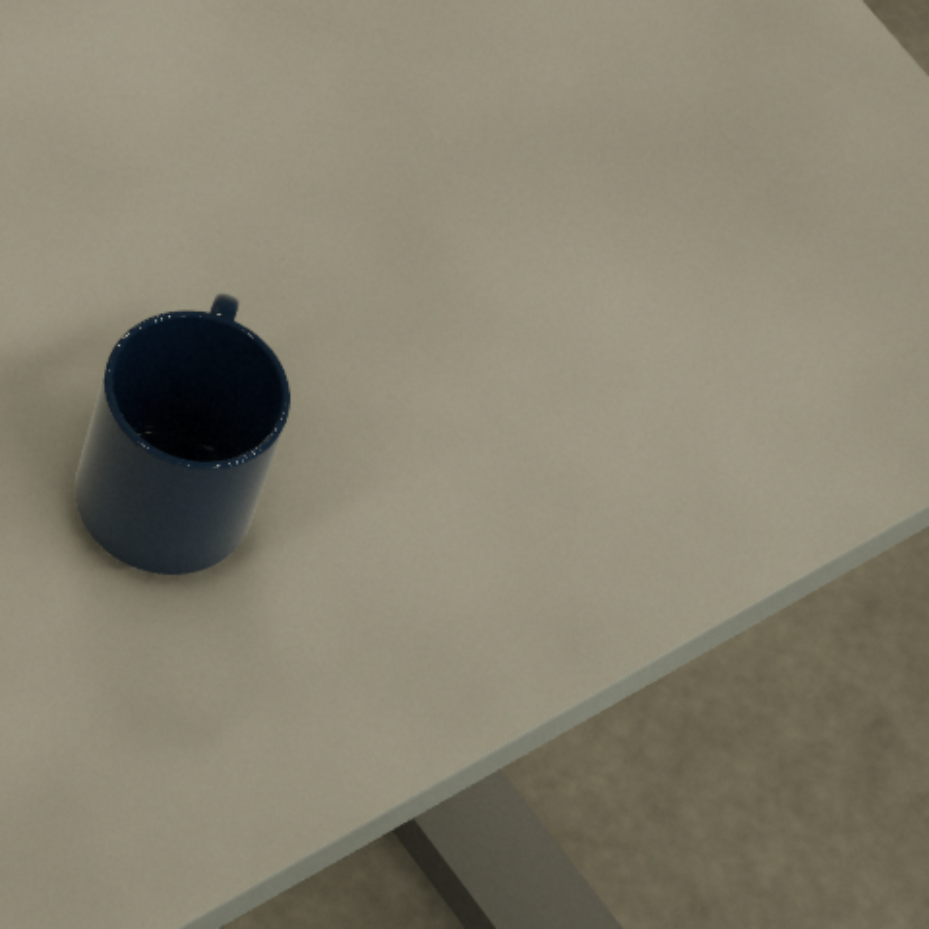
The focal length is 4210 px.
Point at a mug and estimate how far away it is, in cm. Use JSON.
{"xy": [206, 442], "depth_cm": 187.2}
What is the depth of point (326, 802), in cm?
179.6
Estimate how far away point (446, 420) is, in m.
1.913
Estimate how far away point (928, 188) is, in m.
2.041
